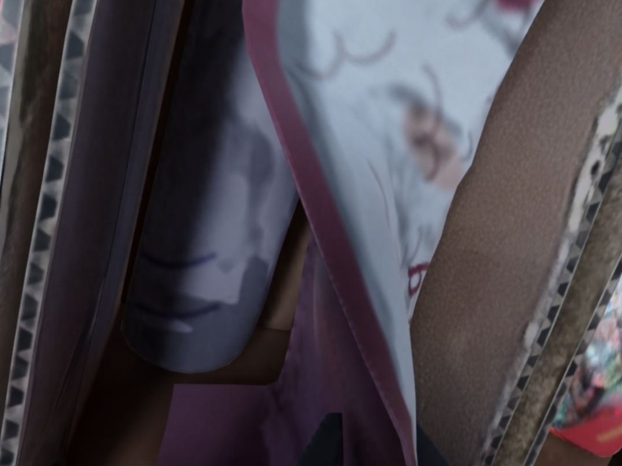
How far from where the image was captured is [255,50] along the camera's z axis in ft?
0.246

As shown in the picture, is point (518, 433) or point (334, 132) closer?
point (334, 132)

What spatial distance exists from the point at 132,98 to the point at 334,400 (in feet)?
0.310

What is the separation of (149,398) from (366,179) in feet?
0.529

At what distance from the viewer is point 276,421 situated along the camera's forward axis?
192mm

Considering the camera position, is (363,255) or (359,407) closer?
(363,255)

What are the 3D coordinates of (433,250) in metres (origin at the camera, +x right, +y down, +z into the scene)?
(0.035, 0.005, 0.144)

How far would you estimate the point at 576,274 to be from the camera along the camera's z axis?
0.139 meters

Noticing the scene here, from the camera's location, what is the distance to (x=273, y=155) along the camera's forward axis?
7.76 inches

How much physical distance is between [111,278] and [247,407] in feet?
0.233

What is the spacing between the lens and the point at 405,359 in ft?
0.252

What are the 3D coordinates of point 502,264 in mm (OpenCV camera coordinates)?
(54, 9, 141)

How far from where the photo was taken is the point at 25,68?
8.9 centimetres

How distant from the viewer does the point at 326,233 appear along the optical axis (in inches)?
2.69

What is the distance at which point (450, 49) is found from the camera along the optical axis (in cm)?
11.7

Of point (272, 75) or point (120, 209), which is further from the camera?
point (120, 209)

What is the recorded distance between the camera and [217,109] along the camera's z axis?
193 millimetres

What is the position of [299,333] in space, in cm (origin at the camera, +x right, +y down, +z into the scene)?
(-0.5, 4.2, 21.1)

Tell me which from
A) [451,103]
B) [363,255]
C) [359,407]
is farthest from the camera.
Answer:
[451,103]

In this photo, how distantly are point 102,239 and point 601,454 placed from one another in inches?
8.42

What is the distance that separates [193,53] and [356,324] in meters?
0.155

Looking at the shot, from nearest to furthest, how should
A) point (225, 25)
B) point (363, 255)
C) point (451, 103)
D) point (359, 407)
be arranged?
point (363, 255), point (359, 407), point (451, 103), point (225, 25)

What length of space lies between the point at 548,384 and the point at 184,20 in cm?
23.4
